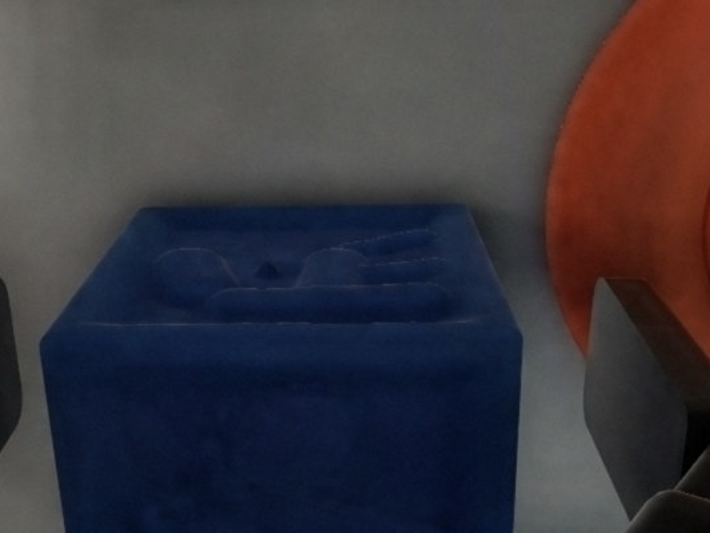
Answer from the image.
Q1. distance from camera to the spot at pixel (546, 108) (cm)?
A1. 14.9 centimetres.

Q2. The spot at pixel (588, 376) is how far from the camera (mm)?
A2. 130 millimetres.

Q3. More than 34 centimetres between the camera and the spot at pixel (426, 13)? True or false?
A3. False.

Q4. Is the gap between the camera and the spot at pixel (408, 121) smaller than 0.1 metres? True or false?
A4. False.

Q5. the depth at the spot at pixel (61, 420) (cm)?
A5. 10.7 centimetres.

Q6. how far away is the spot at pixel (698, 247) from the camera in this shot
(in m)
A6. 0.147 metres.

